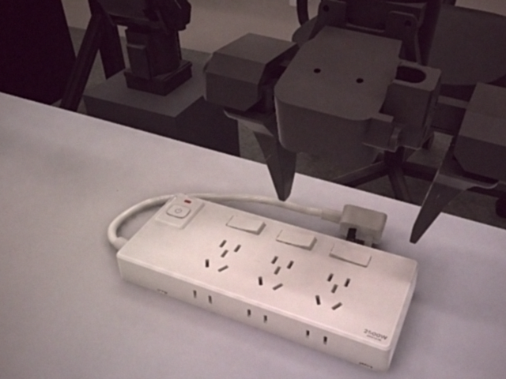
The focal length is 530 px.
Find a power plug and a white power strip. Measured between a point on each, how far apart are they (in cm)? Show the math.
Power plug: pixel (360, 225), depth ≈ 41.0 cm
White power strip: pixel (184, 242), depth ≈ 40.5 cm
Gap across the image ≈ 13.6 cm
Depth gap = 41.0 - 40.5 = 0.5 cm
Total distance = sqrt(gap across the image^2 + depth gap^2) = sqrt(13.6^2 + 0.5^2) = 13.6 cm
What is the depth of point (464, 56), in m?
1.080
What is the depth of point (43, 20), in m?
1.793
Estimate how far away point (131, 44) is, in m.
0.627
